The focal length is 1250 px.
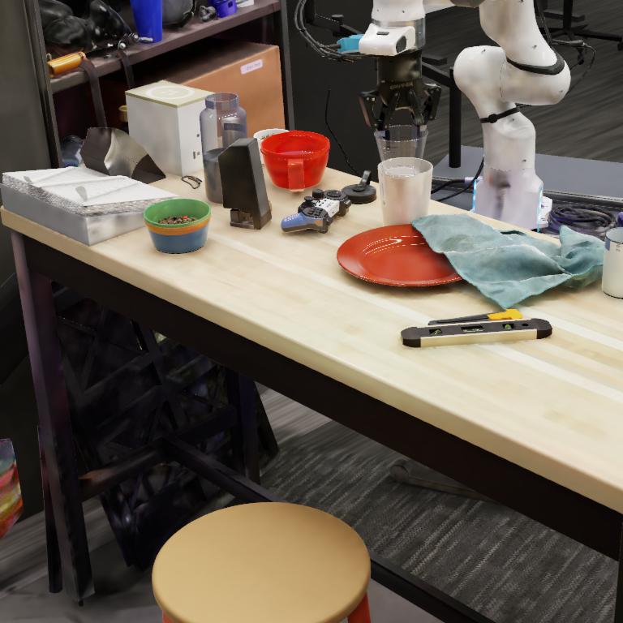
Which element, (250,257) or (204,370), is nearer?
(250,257)

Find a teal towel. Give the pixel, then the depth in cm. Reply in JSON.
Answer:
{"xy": [500, 262], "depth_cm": 203.8}

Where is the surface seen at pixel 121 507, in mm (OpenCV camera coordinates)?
(-440, 453, 2880)

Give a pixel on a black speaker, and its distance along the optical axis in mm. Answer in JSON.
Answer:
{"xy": [242, 174], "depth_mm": 2265}

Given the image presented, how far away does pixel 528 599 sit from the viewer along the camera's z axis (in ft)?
9.30

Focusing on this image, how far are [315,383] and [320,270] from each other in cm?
28.3

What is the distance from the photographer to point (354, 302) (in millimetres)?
2016

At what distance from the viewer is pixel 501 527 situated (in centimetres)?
308.8

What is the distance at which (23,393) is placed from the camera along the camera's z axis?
2976 millimetres

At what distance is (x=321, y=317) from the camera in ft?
6.46

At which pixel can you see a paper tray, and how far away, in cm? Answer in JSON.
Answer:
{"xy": [36, 210], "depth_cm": 235.6}

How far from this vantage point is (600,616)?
2772mm

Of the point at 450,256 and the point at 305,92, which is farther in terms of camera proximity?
the point at 305,92

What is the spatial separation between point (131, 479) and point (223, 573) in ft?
3.60

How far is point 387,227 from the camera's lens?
7.330ft

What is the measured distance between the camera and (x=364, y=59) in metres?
3.62

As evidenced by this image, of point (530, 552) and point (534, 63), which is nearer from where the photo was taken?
point (534, 63)

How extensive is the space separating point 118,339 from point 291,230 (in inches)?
33.04

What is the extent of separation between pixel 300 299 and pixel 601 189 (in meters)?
1.20

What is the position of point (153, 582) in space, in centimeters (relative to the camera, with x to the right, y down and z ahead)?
(-24.2, 41.4, 190.7)
